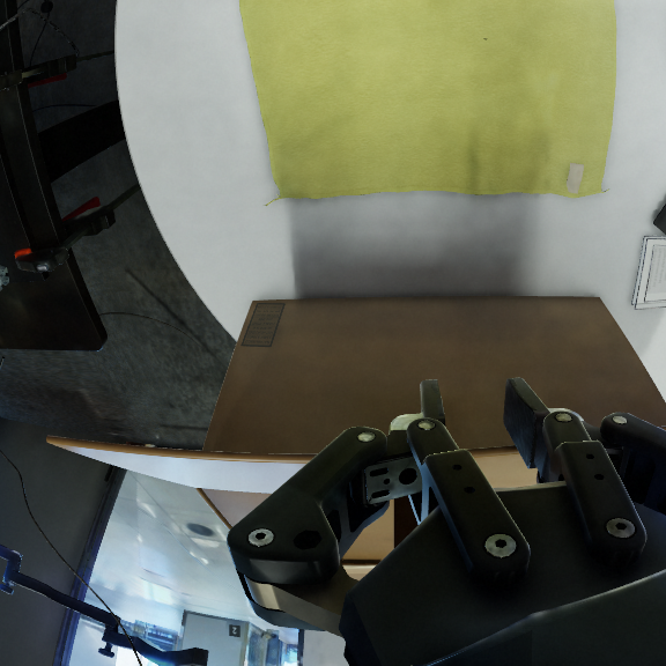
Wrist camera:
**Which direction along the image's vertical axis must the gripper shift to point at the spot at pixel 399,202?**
up

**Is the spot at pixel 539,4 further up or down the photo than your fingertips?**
up

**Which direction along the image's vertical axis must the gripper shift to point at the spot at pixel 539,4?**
up

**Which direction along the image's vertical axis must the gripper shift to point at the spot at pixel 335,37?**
up

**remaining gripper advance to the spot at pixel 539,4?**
about 19.7 cm

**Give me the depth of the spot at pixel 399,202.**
about 42.3 cm

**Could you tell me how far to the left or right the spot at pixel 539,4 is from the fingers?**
right by 10.4 cm

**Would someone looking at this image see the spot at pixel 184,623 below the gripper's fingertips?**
yes

